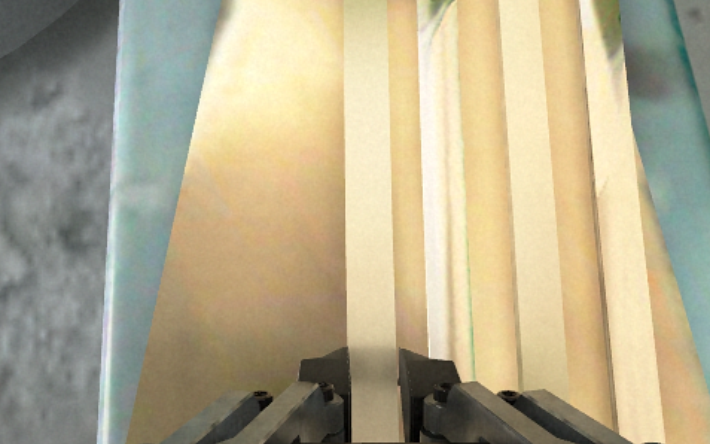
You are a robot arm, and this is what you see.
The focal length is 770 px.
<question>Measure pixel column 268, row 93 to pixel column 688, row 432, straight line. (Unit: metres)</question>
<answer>0.183</answer>
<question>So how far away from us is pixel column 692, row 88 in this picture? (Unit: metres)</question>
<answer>0.285</answer>
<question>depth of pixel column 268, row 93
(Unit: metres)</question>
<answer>0.279</answer>
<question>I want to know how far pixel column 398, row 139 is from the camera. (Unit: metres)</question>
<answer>0.275</answer>
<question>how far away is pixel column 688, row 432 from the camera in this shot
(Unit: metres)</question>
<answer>0.250</answer>
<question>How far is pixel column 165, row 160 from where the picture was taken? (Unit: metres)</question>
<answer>0.274</answer>
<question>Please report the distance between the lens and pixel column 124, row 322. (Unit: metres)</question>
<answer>0.259</answer>
